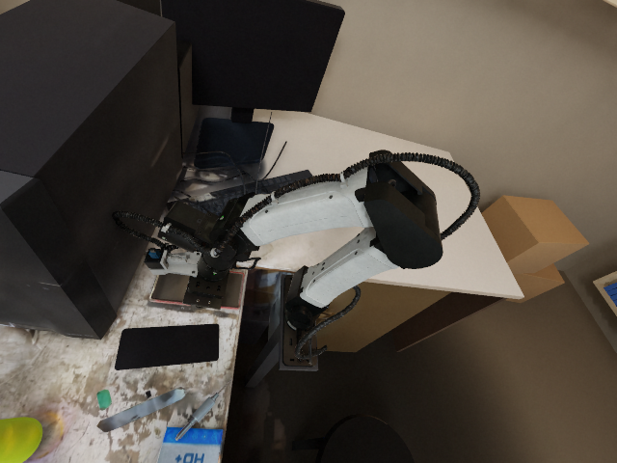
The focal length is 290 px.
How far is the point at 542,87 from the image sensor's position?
3.717ft

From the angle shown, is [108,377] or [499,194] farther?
[499,194]

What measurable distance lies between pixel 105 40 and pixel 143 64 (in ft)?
0.19

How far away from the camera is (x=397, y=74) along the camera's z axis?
42.34 inches

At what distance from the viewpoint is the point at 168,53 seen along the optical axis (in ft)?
1.68

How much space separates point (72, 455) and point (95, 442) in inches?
1.12

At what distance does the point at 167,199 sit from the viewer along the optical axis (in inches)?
27.61

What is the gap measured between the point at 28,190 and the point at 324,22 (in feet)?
2.65

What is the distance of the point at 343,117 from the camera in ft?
3.96

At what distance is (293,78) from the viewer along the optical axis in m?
0.89

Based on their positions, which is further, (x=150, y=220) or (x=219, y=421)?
(x=219, y=421)

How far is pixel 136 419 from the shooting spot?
465 mm

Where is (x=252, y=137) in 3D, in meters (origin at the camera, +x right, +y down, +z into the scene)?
(-0.188, -0.313, 0.958)

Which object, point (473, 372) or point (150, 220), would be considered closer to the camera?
point (150, 220)

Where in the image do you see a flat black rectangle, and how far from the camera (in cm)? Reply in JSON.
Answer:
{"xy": [149, 354], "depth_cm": 52.2}

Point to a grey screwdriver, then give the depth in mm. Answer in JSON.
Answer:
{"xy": [201, 415], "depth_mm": 481}

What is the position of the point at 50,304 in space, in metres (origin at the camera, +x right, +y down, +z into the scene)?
(-0.347, 0.098, 0.388)

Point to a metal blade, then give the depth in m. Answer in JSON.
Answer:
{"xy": [126, 419], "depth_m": 0.461}

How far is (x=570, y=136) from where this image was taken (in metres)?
1.32

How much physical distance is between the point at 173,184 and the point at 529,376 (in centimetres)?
209.3
